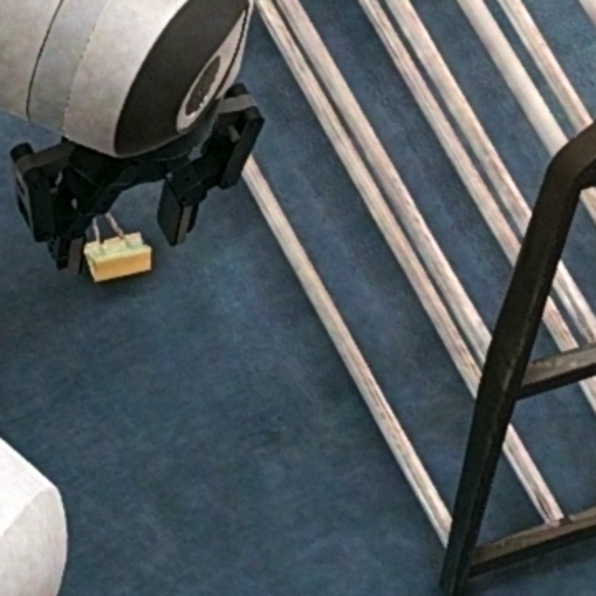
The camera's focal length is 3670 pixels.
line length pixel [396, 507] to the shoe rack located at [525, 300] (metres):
0.28
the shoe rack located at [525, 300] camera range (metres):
1.71
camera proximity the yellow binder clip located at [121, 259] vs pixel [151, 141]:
pixel [151, 141]
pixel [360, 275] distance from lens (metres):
2.05
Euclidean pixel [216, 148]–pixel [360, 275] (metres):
0.13
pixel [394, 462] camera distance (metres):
1.98
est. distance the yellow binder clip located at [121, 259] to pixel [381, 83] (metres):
0.21
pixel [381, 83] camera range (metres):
2.13
